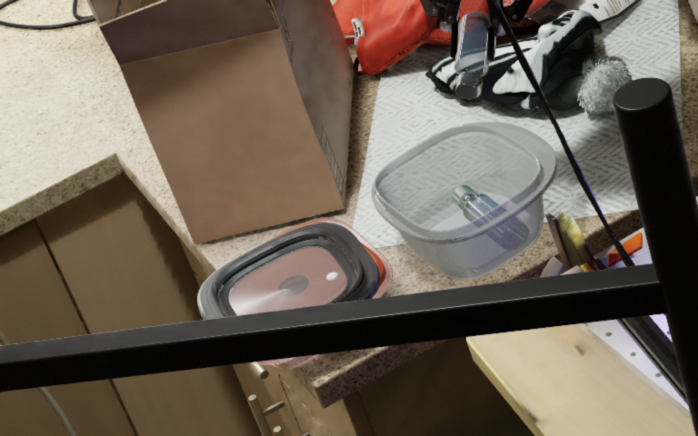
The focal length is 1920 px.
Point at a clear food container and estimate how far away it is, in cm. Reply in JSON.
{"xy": [444, 237], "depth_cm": 189.1}
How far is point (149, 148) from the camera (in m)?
2.354
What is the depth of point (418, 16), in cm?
224.2
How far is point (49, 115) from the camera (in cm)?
249.6
